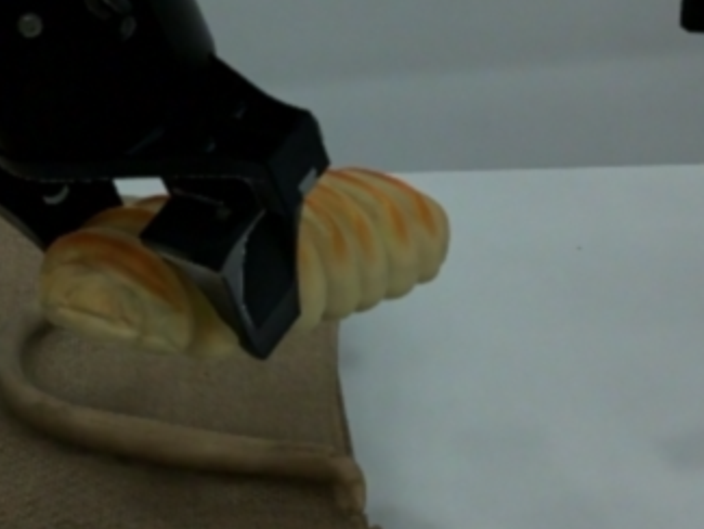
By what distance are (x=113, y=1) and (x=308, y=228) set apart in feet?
0.449

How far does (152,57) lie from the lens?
418 mm

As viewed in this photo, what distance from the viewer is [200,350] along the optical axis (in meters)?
0.465

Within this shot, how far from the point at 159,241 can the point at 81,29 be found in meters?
0.059

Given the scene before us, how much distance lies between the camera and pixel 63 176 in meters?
0.421

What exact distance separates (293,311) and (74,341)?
23.7 centimetres

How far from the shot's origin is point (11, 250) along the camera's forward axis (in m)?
0.771

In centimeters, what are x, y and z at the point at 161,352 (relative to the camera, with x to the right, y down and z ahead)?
(-5.4, 2.5, 46.2)

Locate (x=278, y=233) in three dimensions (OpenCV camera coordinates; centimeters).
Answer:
(-2.1, -0.9, 46.2)

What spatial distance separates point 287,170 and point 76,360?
0.306 metres

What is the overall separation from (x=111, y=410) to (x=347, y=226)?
0.183 metres

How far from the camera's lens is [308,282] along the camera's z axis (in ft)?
1.613

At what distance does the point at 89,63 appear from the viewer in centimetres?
40.2

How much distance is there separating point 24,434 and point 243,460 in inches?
3.50

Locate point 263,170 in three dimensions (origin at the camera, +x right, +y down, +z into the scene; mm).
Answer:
(-22, -23, 397)

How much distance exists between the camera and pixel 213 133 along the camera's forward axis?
0.413 meters

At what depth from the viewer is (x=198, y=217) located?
420mm

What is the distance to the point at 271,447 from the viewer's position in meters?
0.623

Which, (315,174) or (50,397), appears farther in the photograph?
(50,397)
